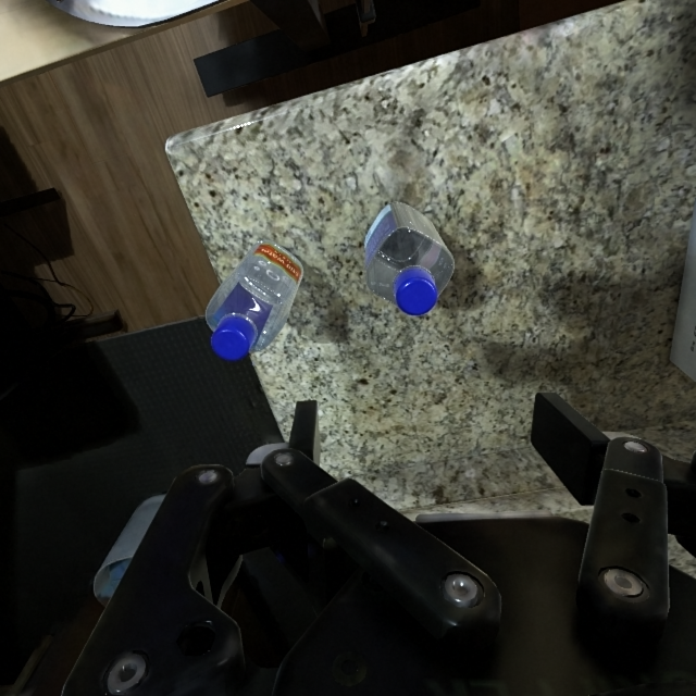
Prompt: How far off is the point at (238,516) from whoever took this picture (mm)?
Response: about 106 mm

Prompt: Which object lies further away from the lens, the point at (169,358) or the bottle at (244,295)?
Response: the point at (169,358)

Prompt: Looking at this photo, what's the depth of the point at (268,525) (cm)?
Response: about 11 cm

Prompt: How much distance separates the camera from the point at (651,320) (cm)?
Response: about 51 cm

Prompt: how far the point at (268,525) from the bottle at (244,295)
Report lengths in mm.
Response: about 272 mm

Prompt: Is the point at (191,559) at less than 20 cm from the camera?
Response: yep

